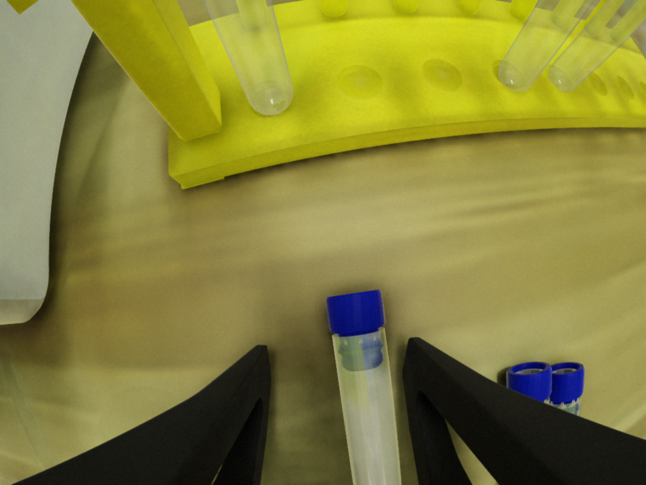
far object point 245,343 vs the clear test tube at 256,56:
point 245,343
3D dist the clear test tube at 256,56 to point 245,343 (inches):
3
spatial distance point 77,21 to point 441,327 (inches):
9
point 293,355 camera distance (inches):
4
